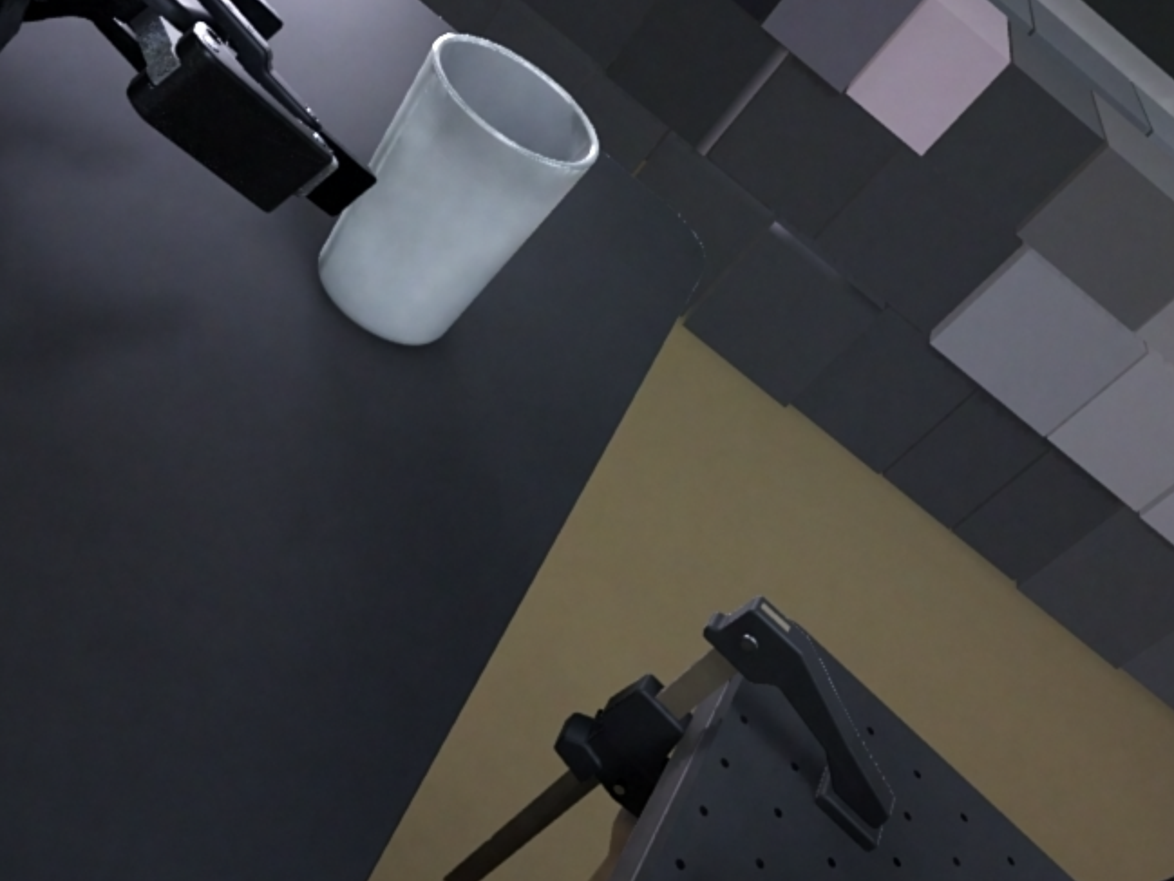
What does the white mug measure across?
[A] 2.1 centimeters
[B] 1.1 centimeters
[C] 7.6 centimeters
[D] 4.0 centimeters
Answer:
C
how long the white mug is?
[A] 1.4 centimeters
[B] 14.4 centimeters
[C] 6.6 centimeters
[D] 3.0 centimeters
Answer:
B
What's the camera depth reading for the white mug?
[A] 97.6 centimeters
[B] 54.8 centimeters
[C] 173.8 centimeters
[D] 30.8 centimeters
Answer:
B
